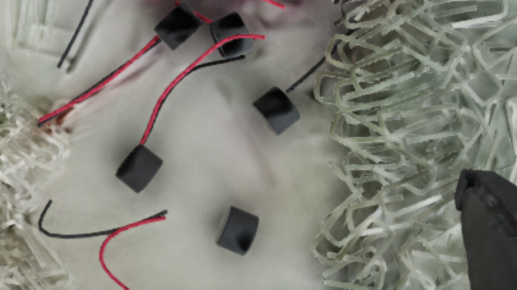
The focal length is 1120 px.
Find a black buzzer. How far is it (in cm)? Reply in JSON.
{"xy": [271, 104], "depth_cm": 30.4}
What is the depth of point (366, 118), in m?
0.300
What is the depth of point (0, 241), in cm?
30.7
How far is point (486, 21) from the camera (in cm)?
30.1
